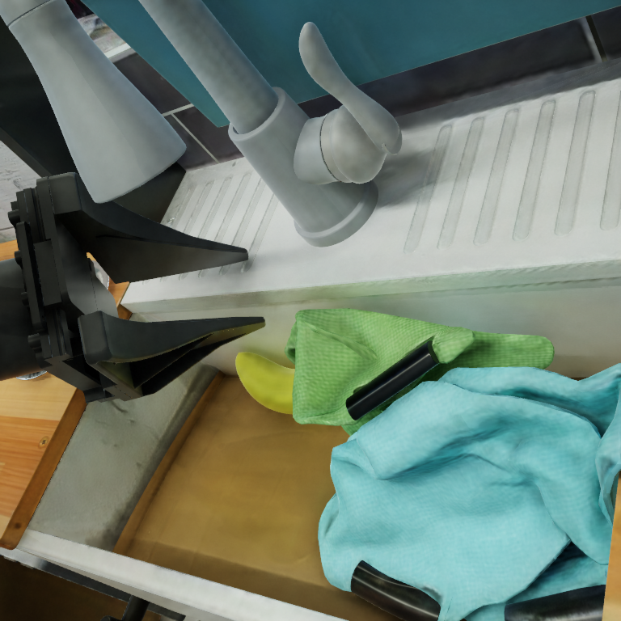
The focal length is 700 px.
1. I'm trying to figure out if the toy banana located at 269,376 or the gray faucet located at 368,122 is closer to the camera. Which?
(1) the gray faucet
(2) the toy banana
(1)
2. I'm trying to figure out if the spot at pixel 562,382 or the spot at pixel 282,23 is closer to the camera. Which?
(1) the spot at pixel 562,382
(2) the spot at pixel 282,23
(1)
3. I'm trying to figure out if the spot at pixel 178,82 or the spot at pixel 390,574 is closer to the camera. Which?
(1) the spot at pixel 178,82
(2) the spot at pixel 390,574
(2)
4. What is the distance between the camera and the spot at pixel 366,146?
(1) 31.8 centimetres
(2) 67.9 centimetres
(1)
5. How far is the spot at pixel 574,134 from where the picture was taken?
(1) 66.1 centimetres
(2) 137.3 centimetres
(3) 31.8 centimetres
(3)
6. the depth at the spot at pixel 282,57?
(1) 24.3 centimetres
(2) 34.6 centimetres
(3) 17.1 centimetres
(2)
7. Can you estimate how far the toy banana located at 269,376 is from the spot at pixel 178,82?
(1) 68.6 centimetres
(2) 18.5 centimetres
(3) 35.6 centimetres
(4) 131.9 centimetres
(2)
